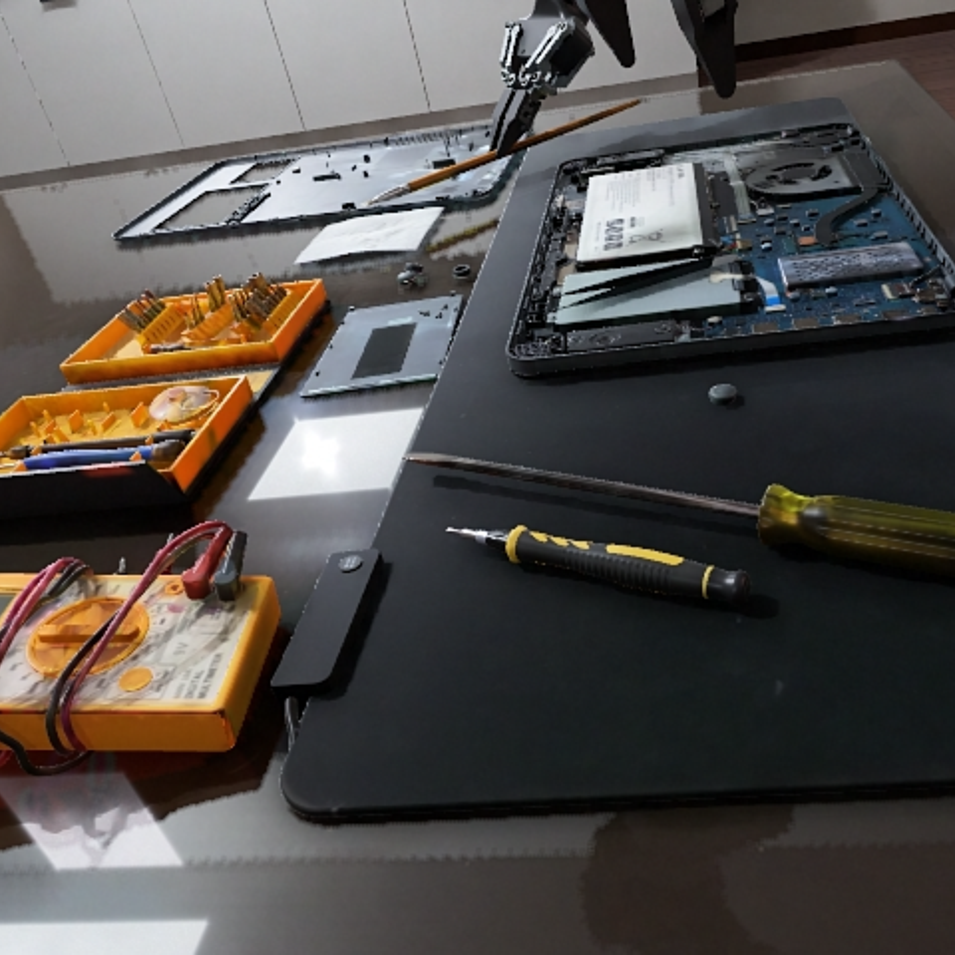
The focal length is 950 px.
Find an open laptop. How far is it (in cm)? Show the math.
Pixel: (828, 209)
Opposite edges: (529, 269), (927, 224)
Span in the image = sqrt((927 - 529)^2 + (269 - 224)^2) = 401 px
True span: about 25.5 cm
Distance from the camera = focal length * true span / span in the image = 950 * 25.5 / 401 = 60.4 cm
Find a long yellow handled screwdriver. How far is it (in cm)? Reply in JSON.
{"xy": [922, 532], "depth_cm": 33.5}
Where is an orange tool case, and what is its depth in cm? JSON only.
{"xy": [259, 347], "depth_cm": 58.8}
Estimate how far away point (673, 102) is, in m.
1.015
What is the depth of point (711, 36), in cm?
36.9
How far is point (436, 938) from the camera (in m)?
0.262
